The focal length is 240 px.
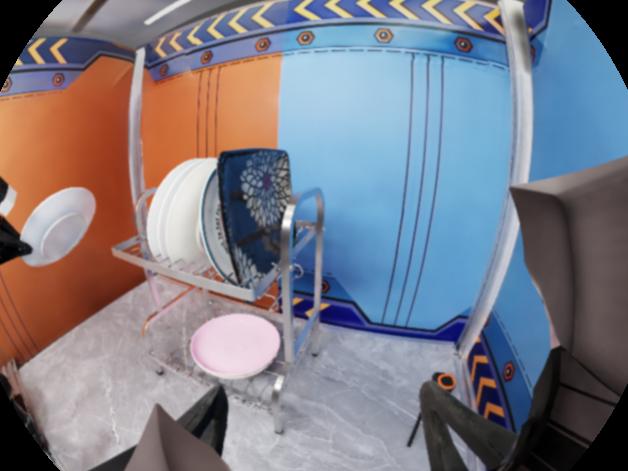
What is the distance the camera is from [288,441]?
320 millimetres

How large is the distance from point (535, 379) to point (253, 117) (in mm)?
851

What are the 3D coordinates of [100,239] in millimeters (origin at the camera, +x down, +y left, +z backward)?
(12, 771, -619)

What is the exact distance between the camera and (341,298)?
0.654 meters

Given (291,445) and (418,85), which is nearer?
(291,445)

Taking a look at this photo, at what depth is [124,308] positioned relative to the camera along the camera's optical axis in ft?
2.009

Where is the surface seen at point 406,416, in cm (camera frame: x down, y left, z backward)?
(37.0, -18.9, -36.4)

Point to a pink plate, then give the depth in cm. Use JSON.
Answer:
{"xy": [246, 342], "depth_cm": 48.6}

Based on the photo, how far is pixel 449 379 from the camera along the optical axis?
0.407 metres

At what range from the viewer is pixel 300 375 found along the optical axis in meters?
0.480

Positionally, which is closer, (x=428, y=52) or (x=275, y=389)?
(x=275, y=389)

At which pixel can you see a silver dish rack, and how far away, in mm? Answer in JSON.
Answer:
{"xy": [285, 281], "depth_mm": 293}

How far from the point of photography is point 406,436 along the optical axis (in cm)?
31.9

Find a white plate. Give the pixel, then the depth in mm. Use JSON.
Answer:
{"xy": [51, 225], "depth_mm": 220}

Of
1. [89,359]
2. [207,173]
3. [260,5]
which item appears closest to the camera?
[207,173]

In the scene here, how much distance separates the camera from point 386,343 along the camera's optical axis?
58.7cm

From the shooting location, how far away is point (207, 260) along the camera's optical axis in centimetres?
36.4

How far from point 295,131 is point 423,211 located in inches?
14.24

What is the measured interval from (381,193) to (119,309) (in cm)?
89.9

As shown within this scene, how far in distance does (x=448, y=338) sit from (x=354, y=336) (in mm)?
295
